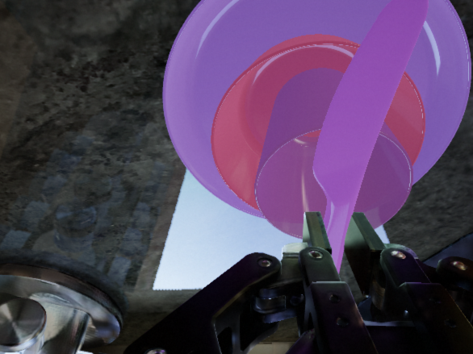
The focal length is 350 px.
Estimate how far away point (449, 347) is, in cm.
7.9
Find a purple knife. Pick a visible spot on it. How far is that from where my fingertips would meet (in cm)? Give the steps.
Where the fingertips would meet: at (331, 230), depth ~ 16.9 cm
Purple knife: at (357, 97), depth ~ 12.2 cm
Ahead = object depth - fingertip depth = 12.2 - 16.9 = -4.7 cm
Right of the fingertips ~ 0.0 cm
Down from the fingertips ~ -5.0 cm
Distance = sqrt(ahead**2 + right**2 + down**2) = sqrt((-4.7)**2 + 0.0**2 + (-5.0)**2) = 6.9 cm
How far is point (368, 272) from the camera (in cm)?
13.4
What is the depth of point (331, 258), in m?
0.121
